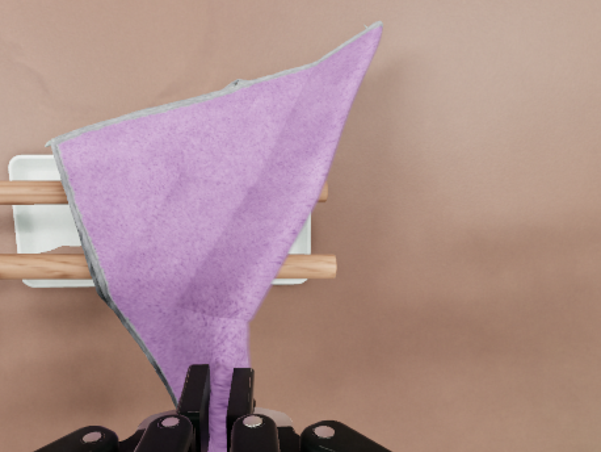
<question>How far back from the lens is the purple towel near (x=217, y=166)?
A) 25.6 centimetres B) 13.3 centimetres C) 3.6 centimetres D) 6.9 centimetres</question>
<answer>A)</answer>
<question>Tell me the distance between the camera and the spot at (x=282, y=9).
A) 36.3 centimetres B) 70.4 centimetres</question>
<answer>A)</answer>
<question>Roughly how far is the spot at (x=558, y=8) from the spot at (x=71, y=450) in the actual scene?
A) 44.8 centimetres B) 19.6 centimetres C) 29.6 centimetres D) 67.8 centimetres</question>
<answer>A)</answer>
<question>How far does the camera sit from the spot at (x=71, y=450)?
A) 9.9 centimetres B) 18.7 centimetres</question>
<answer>A)</answer>
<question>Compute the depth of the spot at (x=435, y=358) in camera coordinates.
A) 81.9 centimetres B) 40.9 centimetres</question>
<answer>B)</answer>
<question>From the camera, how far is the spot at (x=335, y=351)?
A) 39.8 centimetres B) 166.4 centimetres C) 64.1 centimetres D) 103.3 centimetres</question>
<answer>A)</answer>
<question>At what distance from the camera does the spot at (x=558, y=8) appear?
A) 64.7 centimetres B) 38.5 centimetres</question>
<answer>B)</answer>
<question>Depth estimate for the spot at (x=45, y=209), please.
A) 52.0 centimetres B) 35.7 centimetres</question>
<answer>B)</answer>
